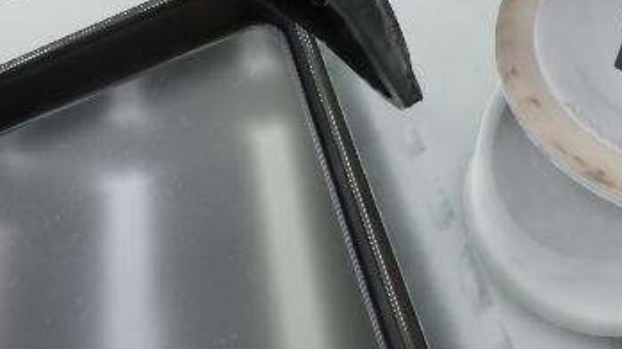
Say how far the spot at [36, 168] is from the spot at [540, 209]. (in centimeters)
22.6 cm
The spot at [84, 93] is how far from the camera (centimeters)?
24.3 cm
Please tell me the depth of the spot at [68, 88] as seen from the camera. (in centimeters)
24.1 cm
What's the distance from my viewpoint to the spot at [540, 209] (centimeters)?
9.3 cm
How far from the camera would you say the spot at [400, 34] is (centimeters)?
8.9 cm
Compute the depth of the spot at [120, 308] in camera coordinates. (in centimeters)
19.5 cm
